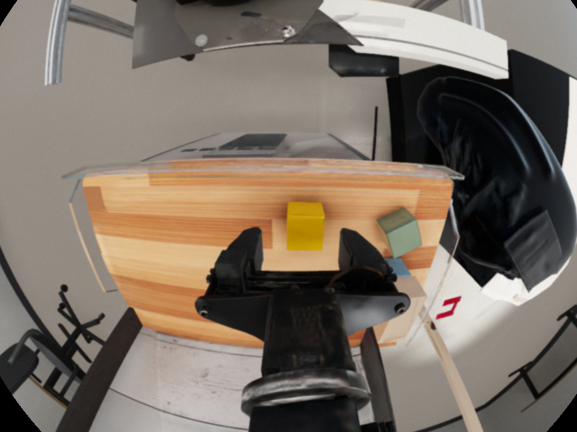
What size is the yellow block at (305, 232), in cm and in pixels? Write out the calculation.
Actual size ≈ 3.9 cm
Opposite edges: (305, 202), (305, 250)
Size in the image = 250 - 202 = 48 px
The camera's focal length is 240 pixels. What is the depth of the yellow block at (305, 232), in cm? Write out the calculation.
Distance from the camera = focal length · actual size / size in the image = 240 · 3.9 / 48 = 19.5 cm
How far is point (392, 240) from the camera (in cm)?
17.9
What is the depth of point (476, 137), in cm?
25.8
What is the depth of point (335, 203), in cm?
19.9
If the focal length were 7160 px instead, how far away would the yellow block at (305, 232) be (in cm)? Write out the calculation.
Distance from the camera = focal length · actual size / size in the image = 7160 · 3.9 / 48 = 581.8 cm
